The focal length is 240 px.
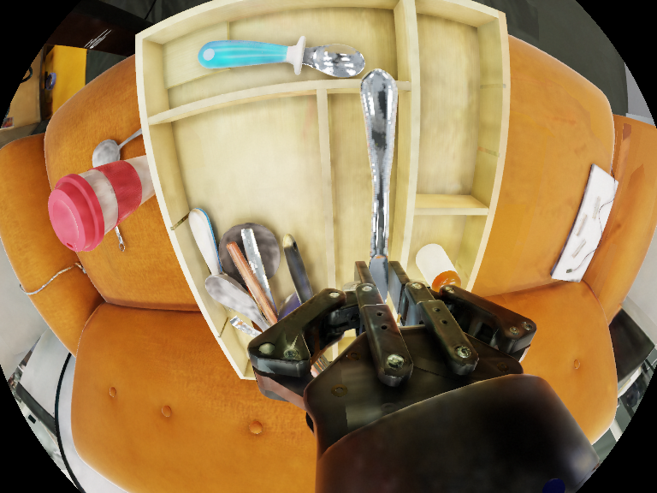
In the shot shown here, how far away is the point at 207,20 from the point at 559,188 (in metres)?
0.604

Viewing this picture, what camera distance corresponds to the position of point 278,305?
28.0 centimetres

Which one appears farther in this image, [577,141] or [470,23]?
[577,141]

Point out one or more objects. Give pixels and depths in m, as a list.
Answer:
- white board [581, 251]: 0.368 m
- spoon [229, 294]: 0.245 m
- white handled utensil [197, 220]: 0.205 m

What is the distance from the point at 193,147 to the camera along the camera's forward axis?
0.184 m

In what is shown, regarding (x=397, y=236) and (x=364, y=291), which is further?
(x=397, y=236)

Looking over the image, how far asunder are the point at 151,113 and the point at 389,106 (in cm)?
18.5

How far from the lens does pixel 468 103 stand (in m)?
0.162

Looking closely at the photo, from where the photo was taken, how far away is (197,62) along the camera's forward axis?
139mm

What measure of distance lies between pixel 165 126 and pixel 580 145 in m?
0.685

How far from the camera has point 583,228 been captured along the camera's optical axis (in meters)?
0.343

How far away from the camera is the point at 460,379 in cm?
6.4

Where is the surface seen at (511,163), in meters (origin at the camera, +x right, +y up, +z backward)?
(0.304, 0.139, -0.302)

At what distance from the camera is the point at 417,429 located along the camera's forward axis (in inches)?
1.28

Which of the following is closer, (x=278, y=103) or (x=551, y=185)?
(x=278, y=103)

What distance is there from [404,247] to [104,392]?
655 mm

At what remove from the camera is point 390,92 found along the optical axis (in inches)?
4.32

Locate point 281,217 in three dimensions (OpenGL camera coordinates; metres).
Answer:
(-0.045, 0.027, -0.221)
